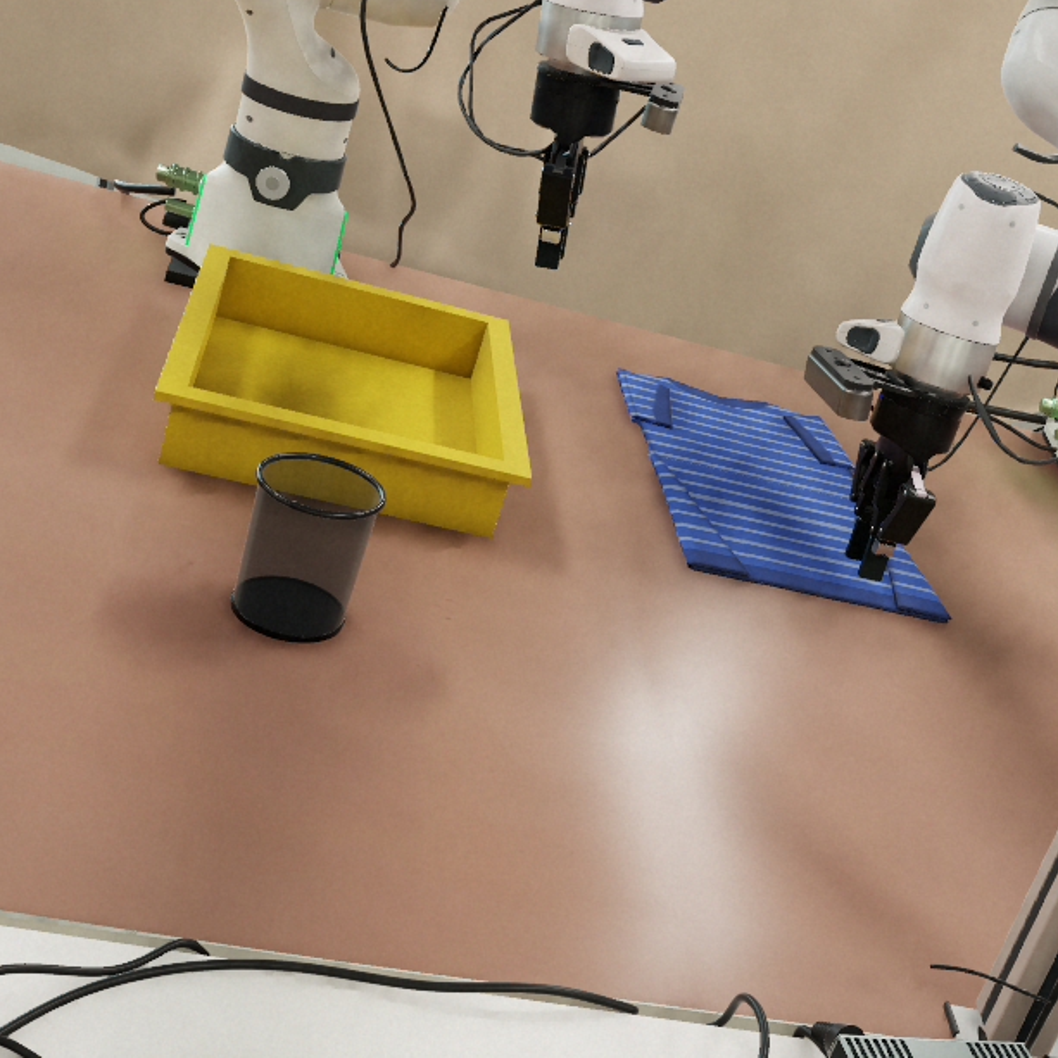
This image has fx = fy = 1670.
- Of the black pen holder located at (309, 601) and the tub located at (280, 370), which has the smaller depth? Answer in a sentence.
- The black pen holder sits closer.
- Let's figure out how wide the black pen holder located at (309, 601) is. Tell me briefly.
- 8 cm, roughly.
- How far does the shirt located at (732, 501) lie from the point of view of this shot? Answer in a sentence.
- It's 161 cm away.
